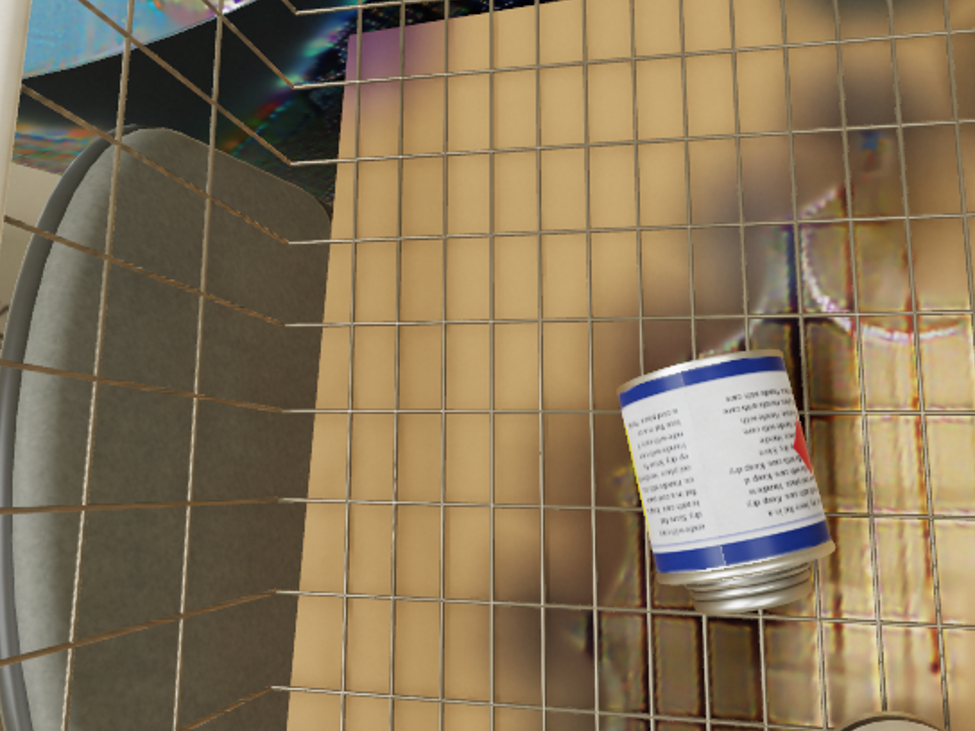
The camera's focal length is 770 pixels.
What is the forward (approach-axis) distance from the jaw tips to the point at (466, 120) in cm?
~32.7 centimetres

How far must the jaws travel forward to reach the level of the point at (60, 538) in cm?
~24.0 centimetres

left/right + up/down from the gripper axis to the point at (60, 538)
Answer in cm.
Left: 21.9 centimetres and down: 10.5 centimetres

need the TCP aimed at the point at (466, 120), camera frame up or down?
Up

